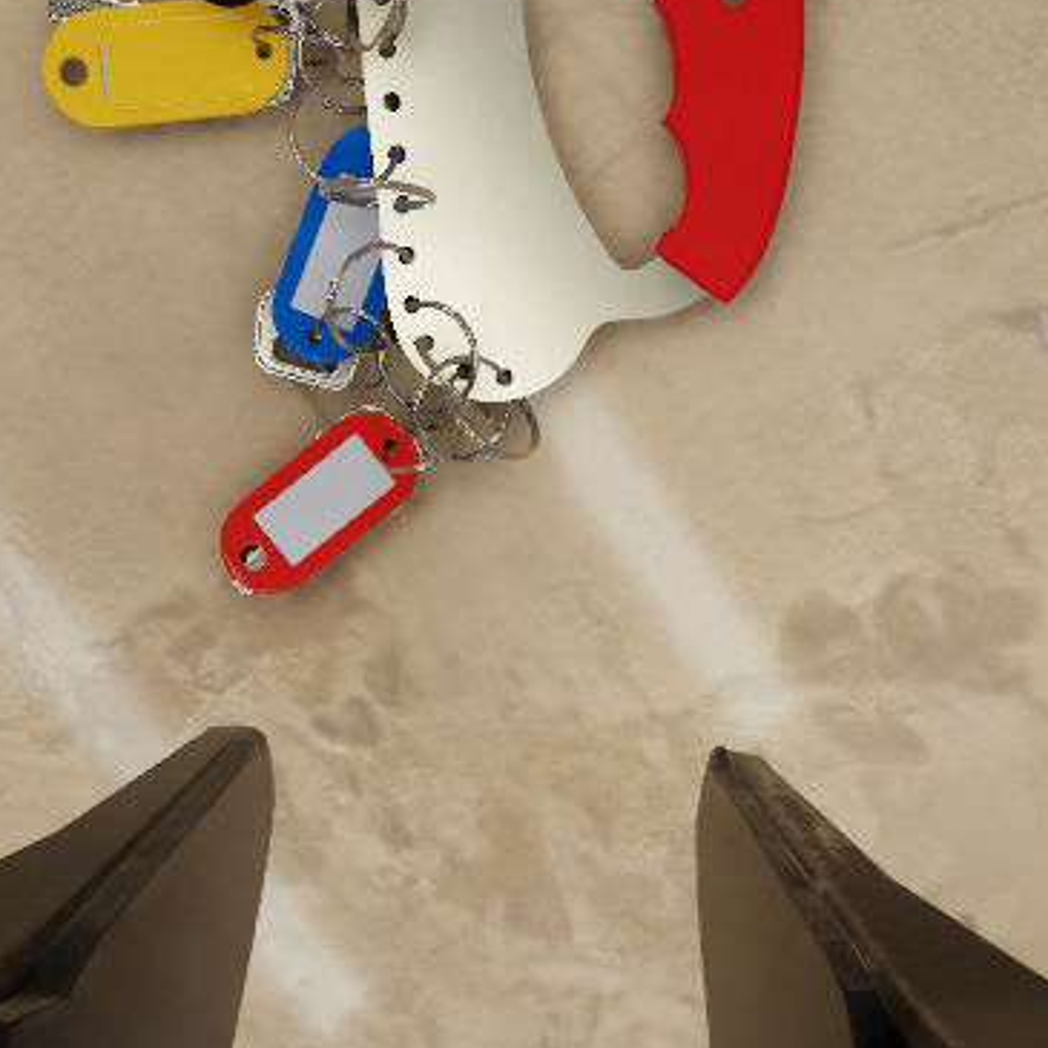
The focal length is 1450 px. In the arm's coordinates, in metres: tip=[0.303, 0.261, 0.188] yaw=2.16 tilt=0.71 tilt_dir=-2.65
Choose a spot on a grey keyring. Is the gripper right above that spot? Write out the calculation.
Grey keyring: at (475, 96)
Spot straight below the gripper: (439, 507)
Error right in the image ≈ 0.005 m
Error up in the image ≈ 0.083 m
Image right, in the arm's axes = (cos(yaw), sin(yaw)) = (cos(2.16), sin(2.16)) = (-0.556, 0.831)
Image up, in the arm's axes = (-sin(yaw), cos(yaw)) = (-0.831, -0.556)
Move = error right × image right + error up × image up = 0.005 × (-0.556, 0.831) + 0.083 × (-0.831, -0.556) = (-0.072, -0.042) m
Goal = tip + move = (0.303, 0.261) + (-0.072, -0.042) = (0.231, 0.219) m
Length of the move = √((-0.072)² + (-0.042)²) = 0.083 m
Lined up (within 0.02 m)? 0.083 ≥ 0.02, so no
